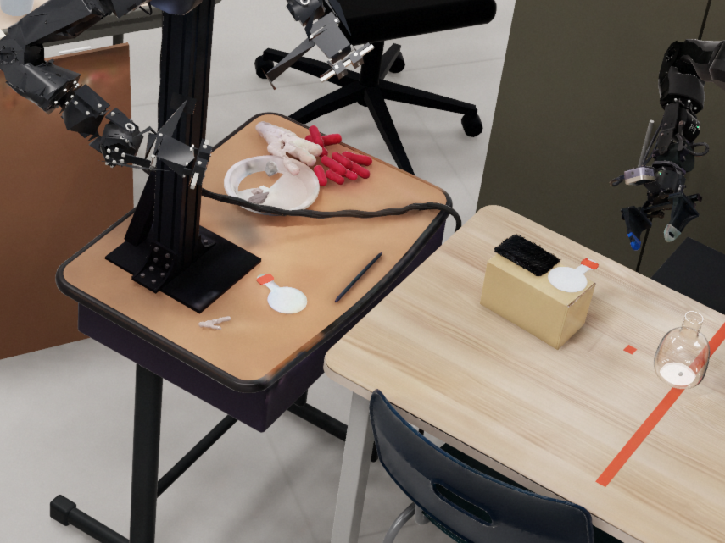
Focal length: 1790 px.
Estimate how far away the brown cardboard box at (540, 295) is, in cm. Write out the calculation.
Actual span: about 21.0 cm
Edge pixels: (486, 265), (585, 321)
Span in the image = sqrt((585 - 486)^2 + (321 - 265)^2) = 114 px
Distance = focal length * actual span / span in the image = 1790 * 21.0 / 114 = 329.7 cm
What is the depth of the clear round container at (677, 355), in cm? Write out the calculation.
Actual span: about 14.2 cm
Edge pixels: (672, 387), (697, 312)
Span in the image = sqrt((697 - 672)^2 + (387 - 312)^2) = 79 px
Distance = focal length * actual span / span in the image = 1790 * 14.2 / 79 = 321.7 cm
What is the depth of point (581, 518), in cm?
291.2
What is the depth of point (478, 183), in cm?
480.3
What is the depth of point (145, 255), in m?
3.285
